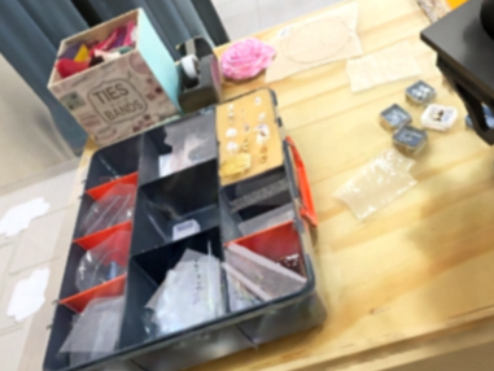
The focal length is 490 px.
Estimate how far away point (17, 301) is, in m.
0.37
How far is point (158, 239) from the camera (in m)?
0.41
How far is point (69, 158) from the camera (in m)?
1.57
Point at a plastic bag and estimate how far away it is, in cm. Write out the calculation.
Position in the image: (388, 177)
Opposite edges: (347, 206), (409, 159)
Apparent span = sqrt((409 - 347)^2 + (206 - 159)^2) = 78 px
Actual span ≈ 6.3 cm
Depth = focal length * actual span / apparent span = 490 * 6.3 / 78 = 39.6 cm
